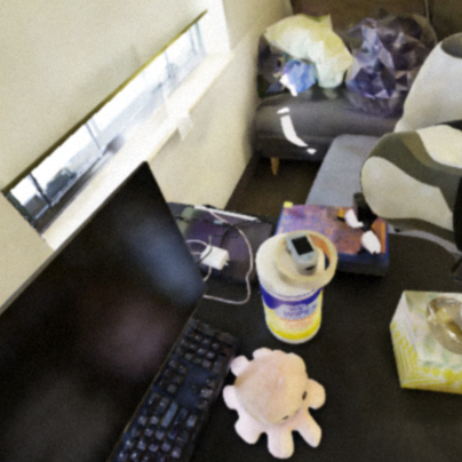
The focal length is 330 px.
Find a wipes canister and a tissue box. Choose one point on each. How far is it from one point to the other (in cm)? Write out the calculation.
Wipes canister: pixel (297, 328), depth: about 58.5 cm
Tissue box: pixel (456, 367), depth: about 45.8 cm
Gap in the image plane: about 19.2 cm
Depth gap = 58.5 - 45.8 = 12.7 cm
Distance = sqrt(gap in the image plane^2 + depth gap^2) = sqrt(19.2^2 + 12.7^2) = 23.0 cm
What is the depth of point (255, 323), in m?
0.68
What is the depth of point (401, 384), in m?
0.55
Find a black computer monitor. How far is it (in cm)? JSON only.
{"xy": [121, 326], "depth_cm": 46.0}
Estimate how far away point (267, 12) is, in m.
1.92
